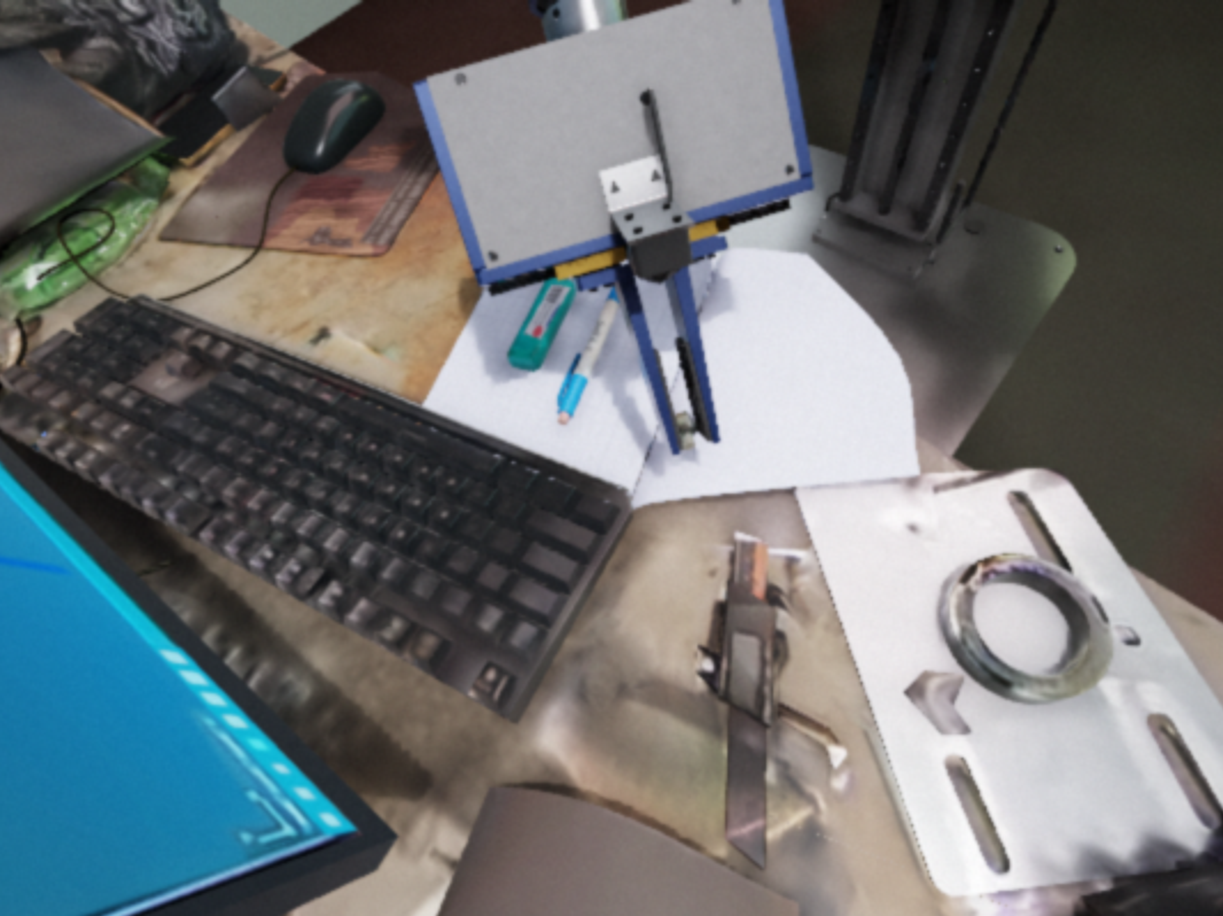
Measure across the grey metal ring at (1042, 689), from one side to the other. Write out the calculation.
Physical span ≈ 6.9 cm
Opposite edges: (996, 694), (1059, 567)
Span in pixels = √((1059 − 996)² + (694 − 567)²) = 142 px
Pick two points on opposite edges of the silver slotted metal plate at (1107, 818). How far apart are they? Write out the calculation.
Physical span ≈ 14.5 cm
Opposite edges: (879, 730), (1167, 628)
Span in pixels = √((1167 − 879)² + (730 − 628)²) = 306 px
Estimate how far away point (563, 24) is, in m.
0.27
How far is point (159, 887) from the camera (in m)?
0.14
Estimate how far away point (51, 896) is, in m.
0.12
